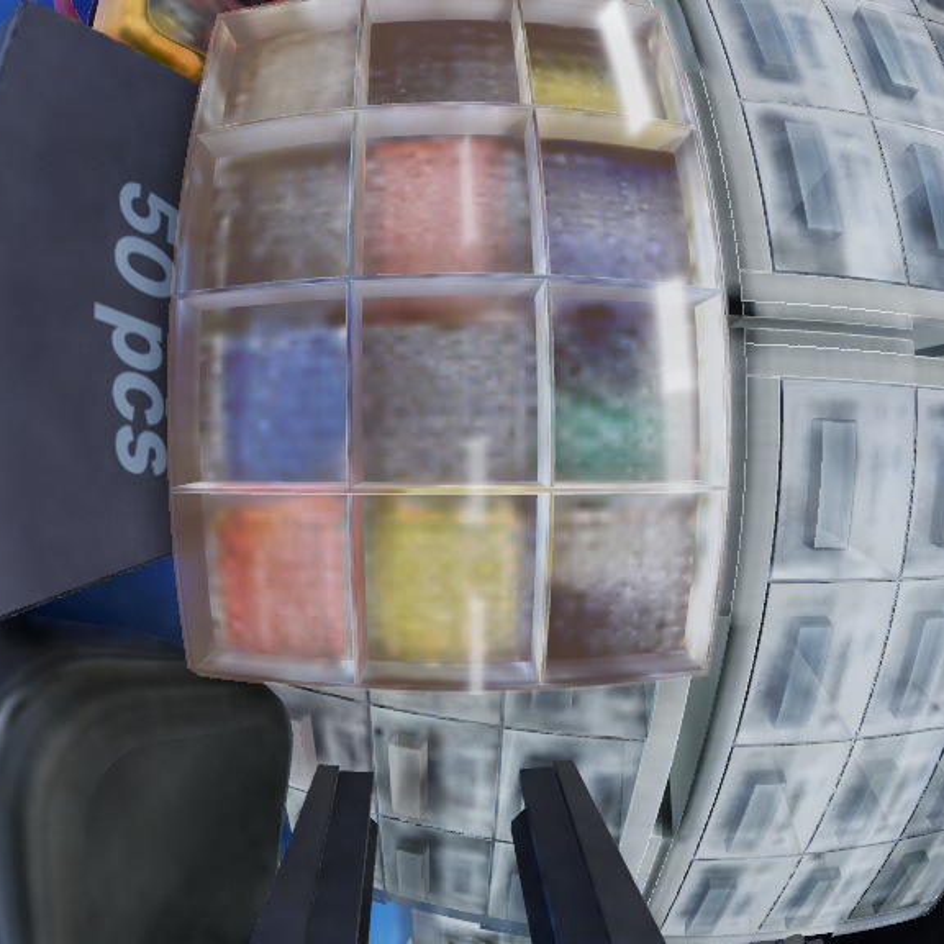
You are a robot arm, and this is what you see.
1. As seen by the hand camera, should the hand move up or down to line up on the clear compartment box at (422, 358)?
up
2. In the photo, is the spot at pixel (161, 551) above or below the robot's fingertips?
above
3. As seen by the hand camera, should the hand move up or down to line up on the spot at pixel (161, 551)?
up
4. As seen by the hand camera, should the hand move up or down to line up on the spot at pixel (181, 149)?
up
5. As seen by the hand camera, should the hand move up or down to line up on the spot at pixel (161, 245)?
up
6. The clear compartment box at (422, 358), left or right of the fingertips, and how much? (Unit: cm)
left: 0.5 centimetres
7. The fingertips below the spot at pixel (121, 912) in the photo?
no
